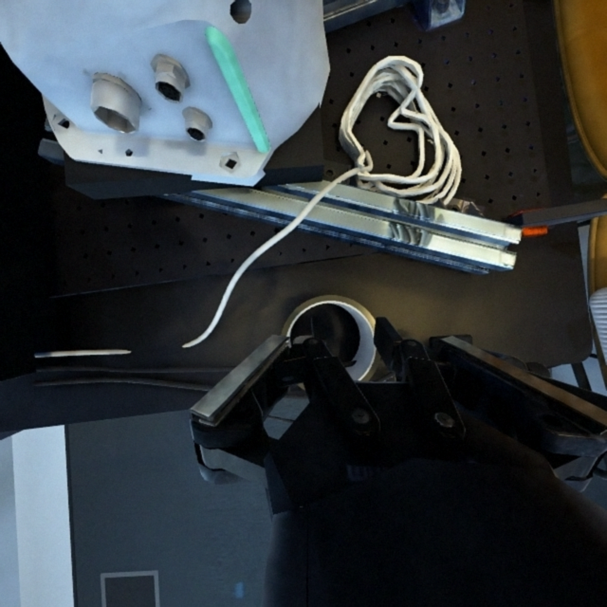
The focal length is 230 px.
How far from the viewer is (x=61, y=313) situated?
247 millimetres

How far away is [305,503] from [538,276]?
0.331 m

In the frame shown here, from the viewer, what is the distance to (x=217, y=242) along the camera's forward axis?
24.0 centimetres

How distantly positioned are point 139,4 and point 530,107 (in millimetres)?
351

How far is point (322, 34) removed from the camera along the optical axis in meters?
0.156

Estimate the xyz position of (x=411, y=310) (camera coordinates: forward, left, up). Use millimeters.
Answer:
(248, -117, -8)

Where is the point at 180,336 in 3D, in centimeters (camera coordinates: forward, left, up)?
(24.8, 13.4, -3.6)

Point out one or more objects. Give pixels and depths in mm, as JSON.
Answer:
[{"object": "white cable coil", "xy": [374, 83], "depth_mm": 223}]

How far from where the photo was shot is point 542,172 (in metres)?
0.241

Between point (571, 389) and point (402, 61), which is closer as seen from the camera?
point (571, 389)

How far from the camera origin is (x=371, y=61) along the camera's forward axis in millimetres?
241

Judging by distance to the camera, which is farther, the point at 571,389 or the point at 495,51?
the point at 495,51

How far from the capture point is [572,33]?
0.317 m

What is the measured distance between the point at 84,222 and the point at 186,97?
0.642 ft

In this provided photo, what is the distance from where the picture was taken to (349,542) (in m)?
0.035

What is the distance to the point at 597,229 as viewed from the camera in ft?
0.968

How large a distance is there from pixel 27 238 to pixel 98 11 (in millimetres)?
232

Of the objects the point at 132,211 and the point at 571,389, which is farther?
the point at 132,211
